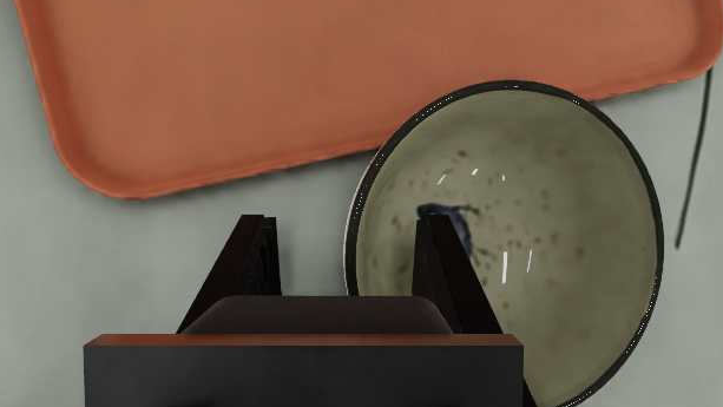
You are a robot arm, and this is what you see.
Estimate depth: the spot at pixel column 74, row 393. 168 millimeters
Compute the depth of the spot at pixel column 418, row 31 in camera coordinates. 189 millimeters
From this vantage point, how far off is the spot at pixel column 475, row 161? 186 millimeters
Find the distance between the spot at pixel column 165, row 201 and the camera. 173 millimeters
